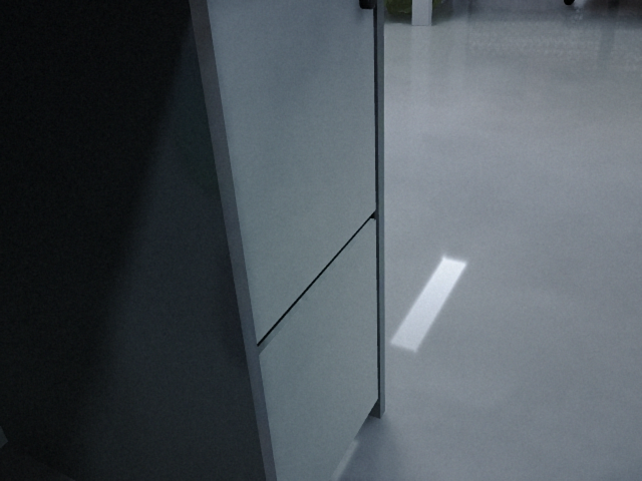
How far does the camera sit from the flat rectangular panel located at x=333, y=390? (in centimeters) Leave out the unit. 70.1
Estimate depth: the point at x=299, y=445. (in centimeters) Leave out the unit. 64.8
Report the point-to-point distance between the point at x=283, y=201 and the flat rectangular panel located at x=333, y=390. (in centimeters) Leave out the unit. 27.7
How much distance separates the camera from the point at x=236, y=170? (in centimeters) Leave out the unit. 44.2
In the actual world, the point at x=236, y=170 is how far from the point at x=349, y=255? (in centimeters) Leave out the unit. 24.2
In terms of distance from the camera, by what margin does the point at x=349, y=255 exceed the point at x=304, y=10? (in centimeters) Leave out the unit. 18.1
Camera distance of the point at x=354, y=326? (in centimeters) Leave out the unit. 71.6
